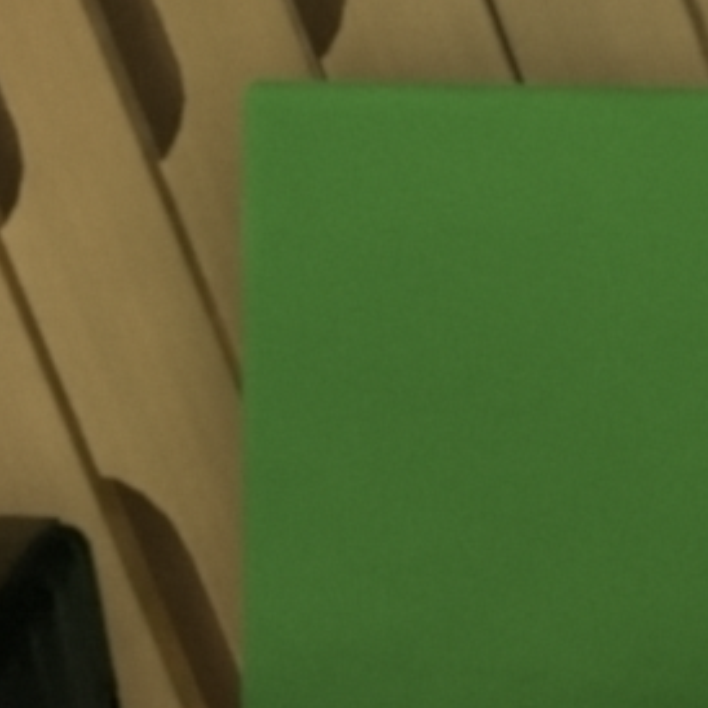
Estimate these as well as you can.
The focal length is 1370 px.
What distance is the green cube at pixel (652, 518) from the camera at? In centimeters, please. Just the number.
6.6

What distance is point (45, 629) from the camera at? In centimeters, please. Just the number.
7.1

What distance is point (332, 631) from the camera at? In centimeters, please. Just the number.
6.8

What distance is point (262, 683) from the camera at? In centimeters, please. Just the number.
6.9

